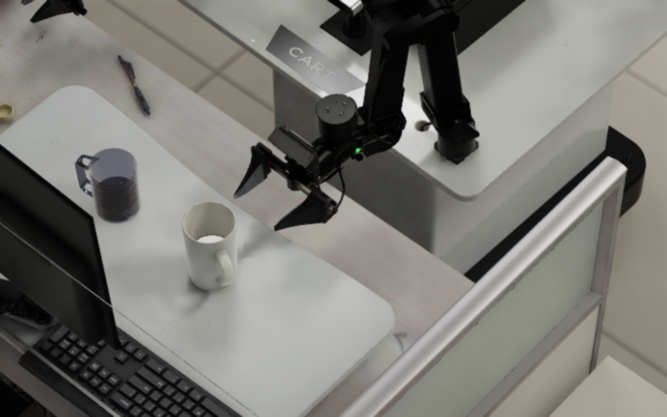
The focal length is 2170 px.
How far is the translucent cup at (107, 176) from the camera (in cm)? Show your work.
Actual span ≈ 11.8 cm
Edge pixels: (102, 150), (117, 223)
Span in the image = √((117 − 102)² + (223 − 150)²) = 75 px
Distance from the camera = focal length × actual span / span in the image = 2170 × 11.8 / 75 = 341.4 cm
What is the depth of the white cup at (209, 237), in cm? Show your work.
Actual span ≈ 14.5 cm
Edge pixels: (209, 200), (209, 291)
Span in the image = 291 − 200 = 91 px
Distance from the camera = focal length × actual span / span in the image = 2170 × 14.5 / 91 = 345.8 cm
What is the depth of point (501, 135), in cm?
359.0
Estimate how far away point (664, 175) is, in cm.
453.0
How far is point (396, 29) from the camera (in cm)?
322.6
